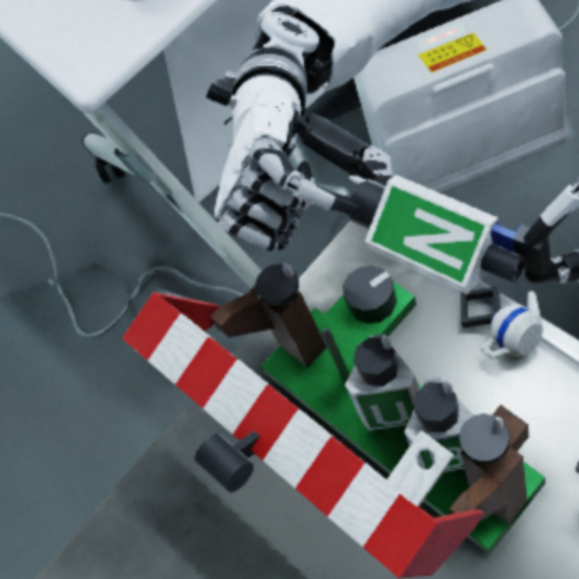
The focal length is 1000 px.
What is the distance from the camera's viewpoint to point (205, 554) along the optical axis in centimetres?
81.1

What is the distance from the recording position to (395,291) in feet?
2.830

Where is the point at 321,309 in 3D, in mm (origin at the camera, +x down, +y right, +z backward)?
(18, 29, -890)

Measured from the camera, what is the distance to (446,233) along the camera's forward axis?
61.4cm

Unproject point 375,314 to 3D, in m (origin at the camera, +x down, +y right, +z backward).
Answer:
(0.021, 0.072, -0.839)

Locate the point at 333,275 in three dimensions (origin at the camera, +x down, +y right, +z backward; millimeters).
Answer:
(-12, 40, -903)

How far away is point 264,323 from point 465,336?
17.6 cm

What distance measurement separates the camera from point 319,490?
24.09 inches

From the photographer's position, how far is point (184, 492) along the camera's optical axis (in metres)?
0.840

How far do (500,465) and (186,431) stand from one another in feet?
0.988

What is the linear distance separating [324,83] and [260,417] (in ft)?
1.238

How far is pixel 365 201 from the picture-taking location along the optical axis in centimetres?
64.4

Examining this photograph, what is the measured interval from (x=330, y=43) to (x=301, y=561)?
440mm

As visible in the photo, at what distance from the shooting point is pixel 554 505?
2.503 ft

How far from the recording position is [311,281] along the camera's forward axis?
0.906 m

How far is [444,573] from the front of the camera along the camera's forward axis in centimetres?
75.9
